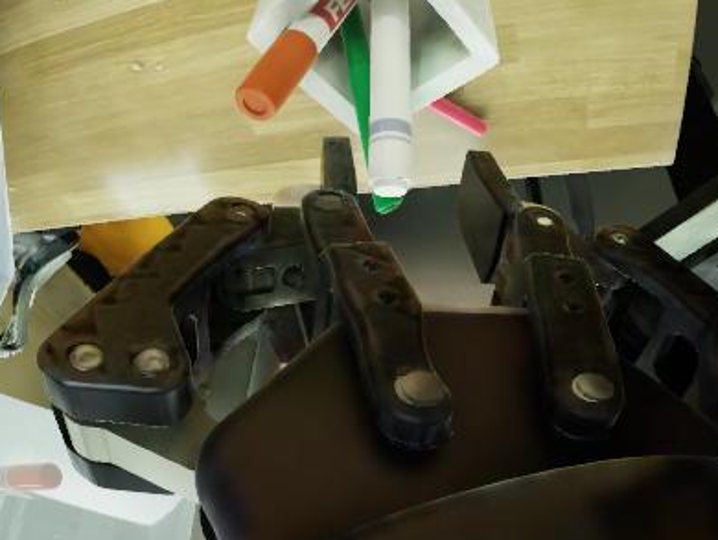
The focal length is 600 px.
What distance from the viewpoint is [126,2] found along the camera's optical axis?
293 mm

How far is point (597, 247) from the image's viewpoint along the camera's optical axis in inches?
5.04

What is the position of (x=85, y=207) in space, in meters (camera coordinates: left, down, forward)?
(0.221, -0.049, 0.449)

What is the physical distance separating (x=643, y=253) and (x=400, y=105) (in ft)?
0.34

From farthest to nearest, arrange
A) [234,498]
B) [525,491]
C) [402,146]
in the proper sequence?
[402,146]
[234,498]
[525,491]

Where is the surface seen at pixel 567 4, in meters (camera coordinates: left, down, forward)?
(-0.110, -0.135, 0.277)

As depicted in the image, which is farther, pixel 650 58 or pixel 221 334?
pixel 650 58

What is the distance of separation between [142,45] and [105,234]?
1616 millimetres

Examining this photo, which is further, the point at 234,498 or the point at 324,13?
the point at 324,13

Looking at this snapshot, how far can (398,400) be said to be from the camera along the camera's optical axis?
77 millimetres

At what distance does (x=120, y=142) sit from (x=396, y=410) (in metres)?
0.37

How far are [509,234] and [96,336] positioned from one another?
0.307ft

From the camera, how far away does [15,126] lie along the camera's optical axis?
0.38 metres

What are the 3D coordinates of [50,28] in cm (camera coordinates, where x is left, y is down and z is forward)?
(18.4, -14.4, 30.7)

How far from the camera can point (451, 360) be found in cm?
9.3

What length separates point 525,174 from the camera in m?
0.38

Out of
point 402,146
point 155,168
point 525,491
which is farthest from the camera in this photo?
point 155,168

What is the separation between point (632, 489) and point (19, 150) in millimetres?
463

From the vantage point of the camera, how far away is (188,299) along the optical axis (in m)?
0.10

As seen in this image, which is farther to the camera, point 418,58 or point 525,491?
point 418,58

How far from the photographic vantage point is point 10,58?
32.5cm

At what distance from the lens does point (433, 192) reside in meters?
1.51

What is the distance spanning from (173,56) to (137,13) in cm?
3.5
